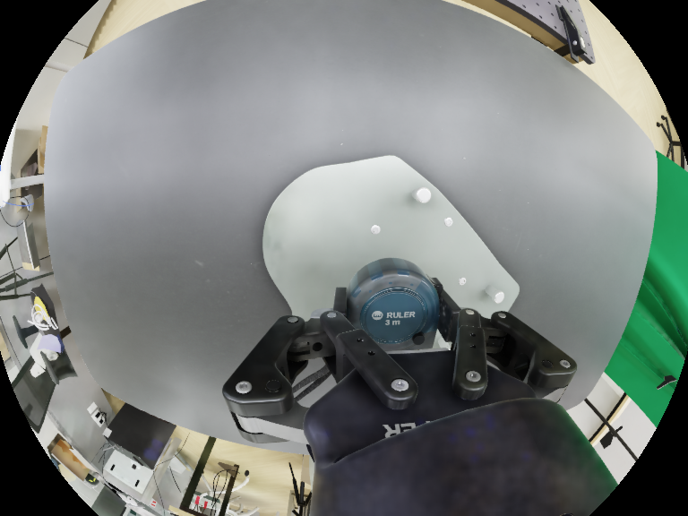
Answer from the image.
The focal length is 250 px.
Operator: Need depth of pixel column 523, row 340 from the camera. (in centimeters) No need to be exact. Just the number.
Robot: 9
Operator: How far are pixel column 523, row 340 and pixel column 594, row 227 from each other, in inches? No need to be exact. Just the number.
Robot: 13
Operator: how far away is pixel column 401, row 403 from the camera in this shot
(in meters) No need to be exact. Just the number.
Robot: 0.06
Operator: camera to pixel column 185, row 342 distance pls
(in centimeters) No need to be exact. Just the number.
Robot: 27
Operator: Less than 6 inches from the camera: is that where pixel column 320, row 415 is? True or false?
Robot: true
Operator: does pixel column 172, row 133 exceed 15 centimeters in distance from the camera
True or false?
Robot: true
